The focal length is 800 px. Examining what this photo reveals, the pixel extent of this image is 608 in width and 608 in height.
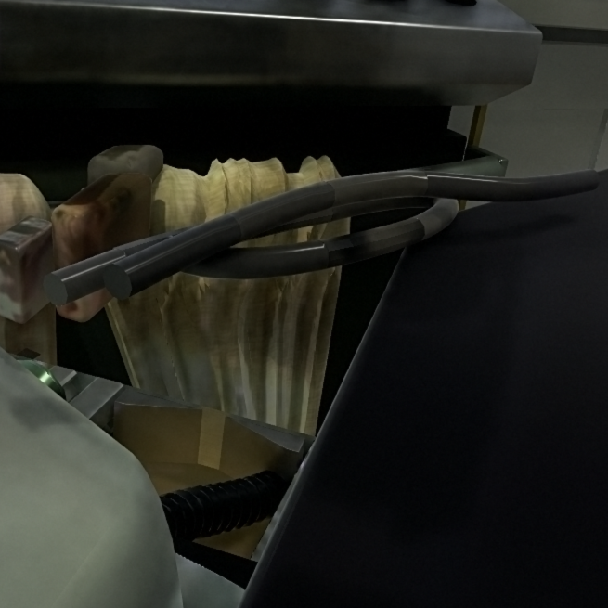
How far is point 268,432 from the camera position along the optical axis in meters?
0.345

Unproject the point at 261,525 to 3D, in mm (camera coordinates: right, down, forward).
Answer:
(-18, 94, 337)

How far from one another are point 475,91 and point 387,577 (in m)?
0.606

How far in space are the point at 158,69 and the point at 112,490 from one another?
15.22 inches

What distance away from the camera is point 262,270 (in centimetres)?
19.7

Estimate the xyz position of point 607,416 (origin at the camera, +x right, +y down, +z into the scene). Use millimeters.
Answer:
(66, 24, 171)

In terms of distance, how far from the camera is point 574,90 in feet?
2.936

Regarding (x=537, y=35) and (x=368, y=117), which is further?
(x=368, y=117)

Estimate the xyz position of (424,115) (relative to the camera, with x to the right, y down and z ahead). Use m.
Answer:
(0.114, -0.177, 0.754)

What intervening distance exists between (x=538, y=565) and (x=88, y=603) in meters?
0.082

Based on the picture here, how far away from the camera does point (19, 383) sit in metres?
0.174

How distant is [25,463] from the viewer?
157 millimetres

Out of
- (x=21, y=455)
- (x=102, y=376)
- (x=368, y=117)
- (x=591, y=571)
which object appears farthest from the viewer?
(x=368, y=117)

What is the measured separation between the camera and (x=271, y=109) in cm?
66.2

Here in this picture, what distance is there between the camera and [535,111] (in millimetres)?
889

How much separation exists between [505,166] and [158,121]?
1.031 feet

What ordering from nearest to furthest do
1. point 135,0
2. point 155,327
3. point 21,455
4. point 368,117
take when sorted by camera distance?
point 21,455
point 135,0
point 155,327
point 368,117

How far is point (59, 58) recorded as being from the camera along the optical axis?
471 mm

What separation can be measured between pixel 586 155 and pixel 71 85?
683 millimetres

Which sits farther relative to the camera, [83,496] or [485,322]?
[485,322]

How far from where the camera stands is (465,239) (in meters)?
0.256

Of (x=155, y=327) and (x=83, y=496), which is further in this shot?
(x=155, y=327)

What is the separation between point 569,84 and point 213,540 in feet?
2.410
